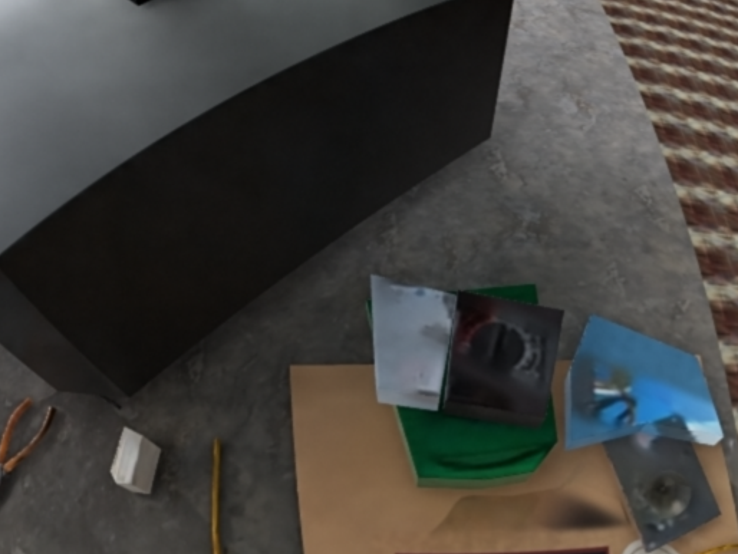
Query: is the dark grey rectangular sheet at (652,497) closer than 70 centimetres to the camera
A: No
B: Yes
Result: B
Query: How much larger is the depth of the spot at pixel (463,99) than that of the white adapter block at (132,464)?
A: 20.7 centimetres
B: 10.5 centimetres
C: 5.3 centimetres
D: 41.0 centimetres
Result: B
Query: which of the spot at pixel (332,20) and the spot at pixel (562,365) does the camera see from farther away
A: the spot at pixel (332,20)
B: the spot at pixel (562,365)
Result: B
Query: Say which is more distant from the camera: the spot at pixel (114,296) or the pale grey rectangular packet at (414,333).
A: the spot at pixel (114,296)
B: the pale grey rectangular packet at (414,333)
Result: B
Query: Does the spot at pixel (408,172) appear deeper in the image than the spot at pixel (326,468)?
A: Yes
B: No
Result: A
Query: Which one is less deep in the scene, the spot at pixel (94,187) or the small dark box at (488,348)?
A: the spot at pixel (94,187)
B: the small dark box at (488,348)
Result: A
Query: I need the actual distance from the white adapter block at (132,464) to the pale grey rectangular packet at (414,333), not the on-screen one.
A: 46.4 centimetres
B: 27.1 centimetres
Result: B
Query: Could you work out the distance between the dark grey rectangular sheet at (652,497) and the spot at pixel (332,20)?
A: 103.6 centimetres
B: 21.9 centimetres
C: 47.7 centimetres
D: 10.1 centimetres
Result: C
